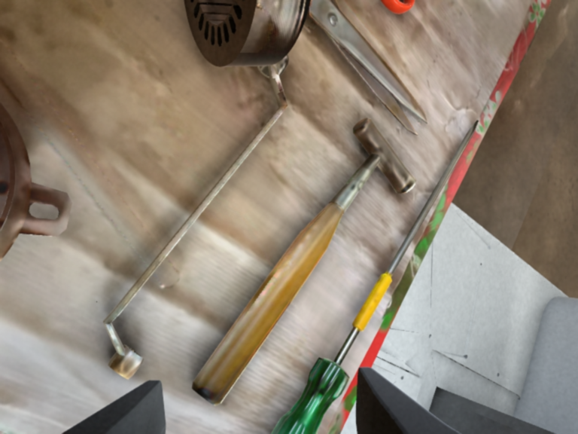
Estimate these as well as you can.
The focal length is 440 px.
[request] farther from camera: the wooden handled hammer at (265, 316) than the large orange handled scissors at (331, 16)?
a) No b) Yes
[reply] a
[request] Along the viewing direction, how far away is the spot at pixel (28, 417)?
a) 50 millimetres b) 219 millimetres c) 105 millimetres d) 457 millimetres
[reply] b
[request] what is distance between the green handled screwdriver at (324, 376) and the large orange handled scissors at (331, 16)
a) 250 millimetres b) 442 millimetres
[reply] a
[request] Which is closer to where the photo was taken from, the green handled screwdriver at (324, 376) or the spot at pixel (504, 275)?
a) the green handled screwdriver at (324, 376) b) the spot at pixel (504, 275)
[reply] a
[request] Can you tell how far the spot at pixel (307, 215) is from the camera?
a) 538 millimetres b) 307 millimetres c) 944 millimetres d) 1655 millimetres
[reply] b
